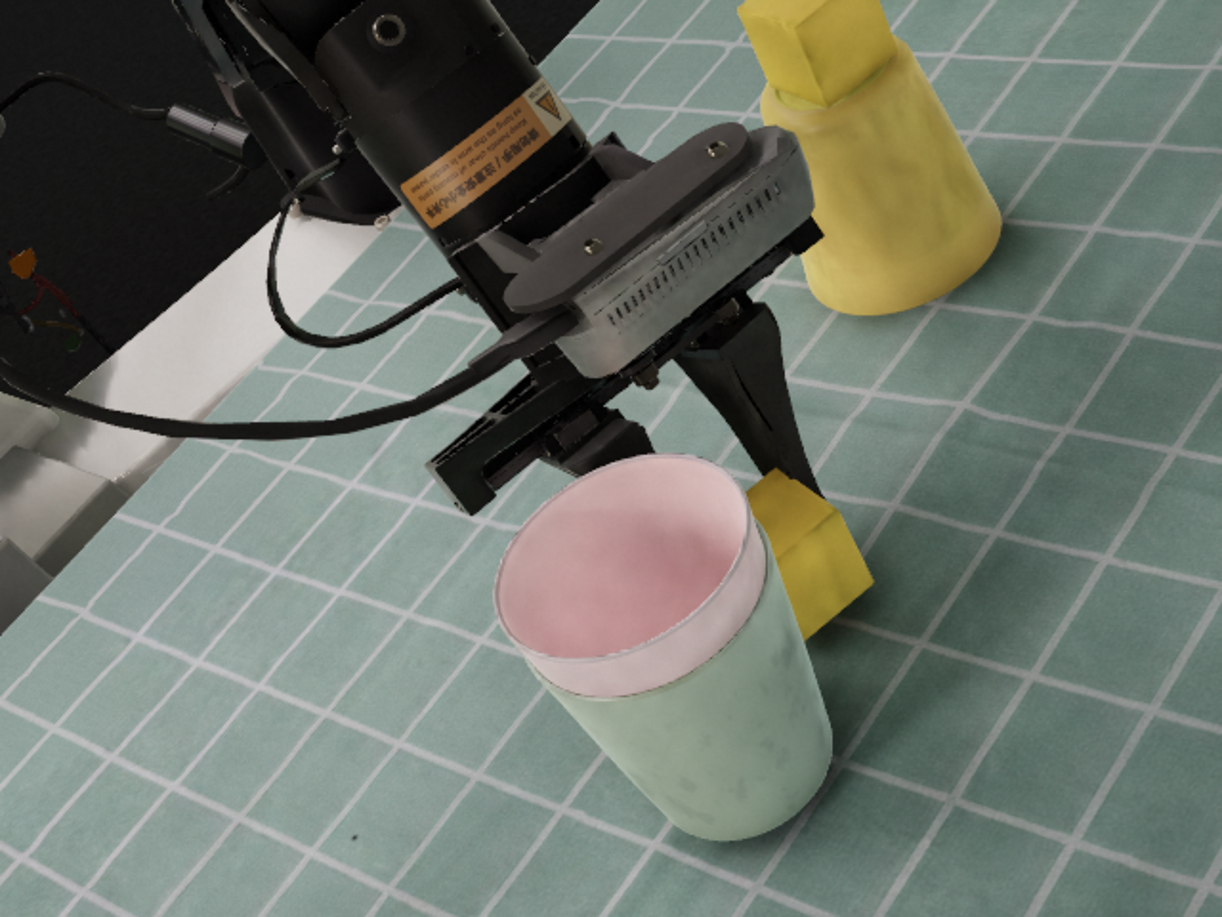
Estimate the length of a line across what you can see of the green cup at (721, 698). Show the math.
Real size ≈ 6.3 cm
Opposite edges: (615, 764), (805, 648)
Size in pixels = √((805 - 615)² + (764 - 648)²) = 223 px
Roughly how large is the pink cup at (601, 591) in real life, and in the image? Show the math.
Real size ≈ 7.5 cm
Opposite edges: (509, 637), (752, 516)
Size in pixels = √((752 - 509)² + (637 - 516)²) = 271 px
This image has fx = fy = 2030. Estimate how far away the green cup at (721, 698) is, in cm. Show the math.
Depth = focal length · real size / size in pixels = 2030 · 6.3 / 223 = 57.3 cm
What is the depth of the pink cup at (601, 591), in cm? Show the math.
Depth = focal length · real size / size in pixels = 2030 · 7.5 / 271 = 56.2 cm
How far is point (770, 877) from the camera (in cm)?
58.6
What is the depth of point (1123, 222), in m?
0.730
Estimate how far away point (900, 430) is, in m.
0.697
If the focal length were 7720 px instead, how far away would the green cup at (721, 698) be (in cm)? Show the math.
Depth = focal length · real size / size in pixels = 7720 · 6.3 / 223 = 218.1 cm
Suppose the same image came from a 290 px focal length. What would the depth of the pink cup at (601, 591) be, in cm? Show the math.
Depth = focal length · real size / size in pixels = 290 · 7.5 / 271 = 8.0 cm
